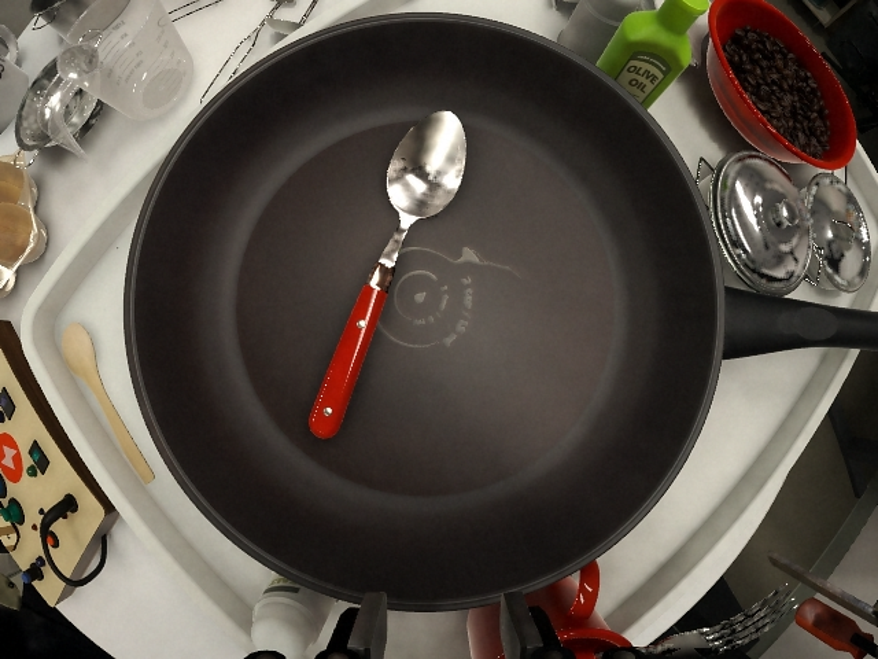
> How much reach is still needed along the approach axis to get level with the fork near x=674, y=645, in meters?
0.012 meters.
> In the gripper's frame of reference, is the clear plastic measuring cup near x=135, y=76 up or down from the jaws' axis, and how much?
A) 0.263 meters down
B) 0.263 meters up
B
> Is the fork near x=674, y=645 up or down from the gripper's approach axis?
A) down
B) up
A
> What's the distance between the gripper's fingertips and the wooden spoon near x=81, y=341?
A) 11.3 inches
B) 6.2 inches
A
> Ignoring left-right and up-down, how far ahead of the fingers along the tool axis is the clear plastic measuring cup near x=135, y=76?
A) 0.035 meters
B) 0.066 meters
A
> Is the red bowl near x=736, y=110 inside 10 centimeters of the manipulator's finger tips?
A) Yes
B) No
B
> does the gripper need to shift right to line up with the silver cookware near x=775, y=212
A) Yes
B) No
A
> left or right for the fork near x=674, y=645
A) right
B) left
A
